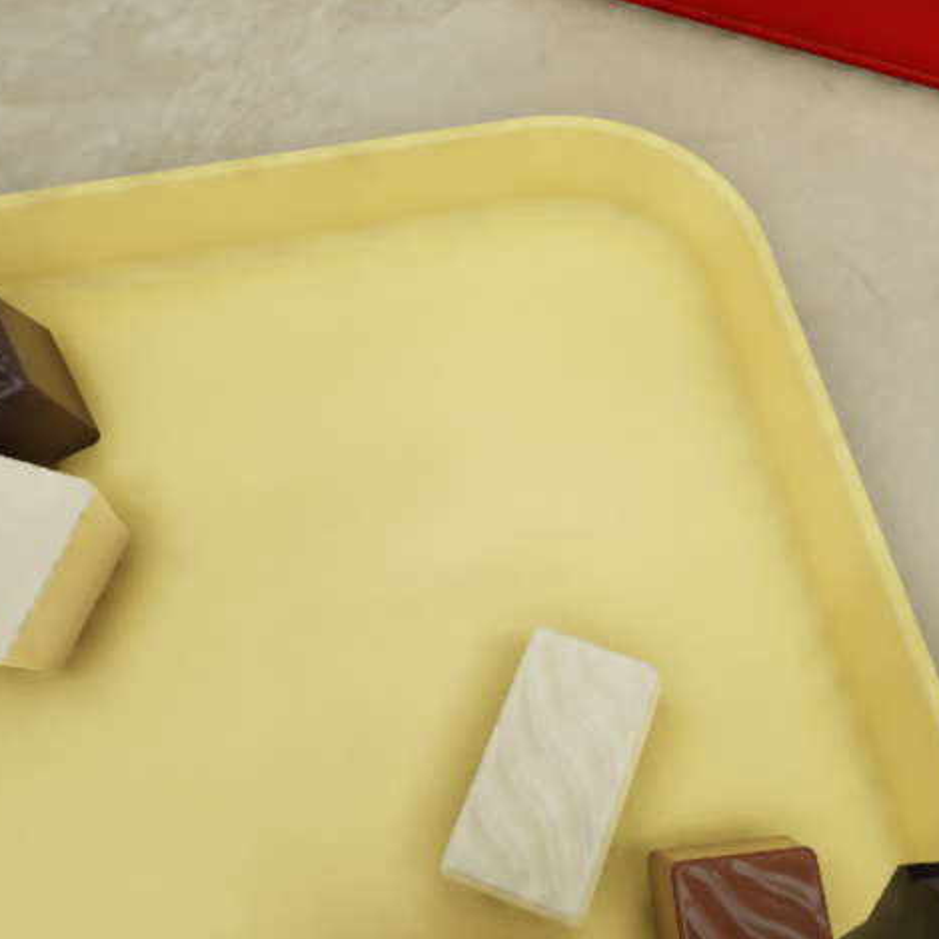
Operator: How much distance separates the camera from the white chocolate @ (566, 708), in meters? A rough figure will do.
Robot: The depth of the white chocolate @ (566, 708) is 0.11 meters.
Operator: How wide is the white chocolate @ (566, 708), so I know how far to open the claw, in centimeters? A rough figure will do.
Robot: The white chocolate @ (566, 708) has a width of 2 centimeters.
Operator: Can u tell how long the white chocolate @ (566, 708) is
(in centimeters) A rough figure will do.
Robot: The longest side of the white chocolate @ (566, 708) is approximately 3 centimeters.
